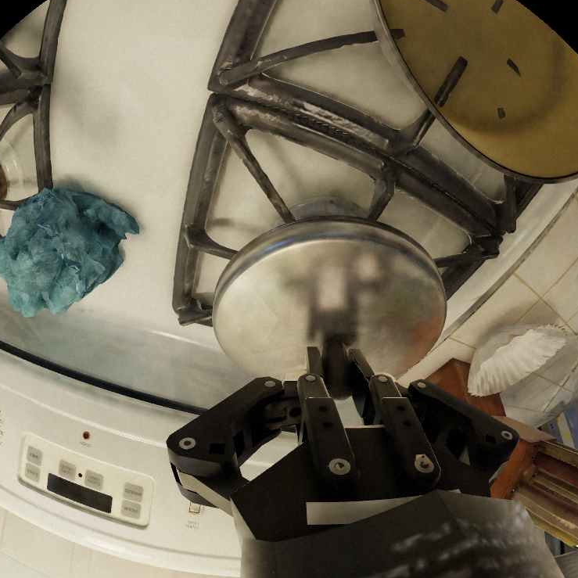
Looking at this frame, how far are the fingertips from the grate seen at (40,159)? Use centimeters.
about 29.2 cm

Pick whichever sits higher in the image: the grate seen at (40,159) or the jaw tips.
the grate seen at (40,159)

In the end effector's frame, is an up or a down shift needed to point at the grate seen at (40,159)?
up

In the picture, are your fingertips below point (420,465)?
no

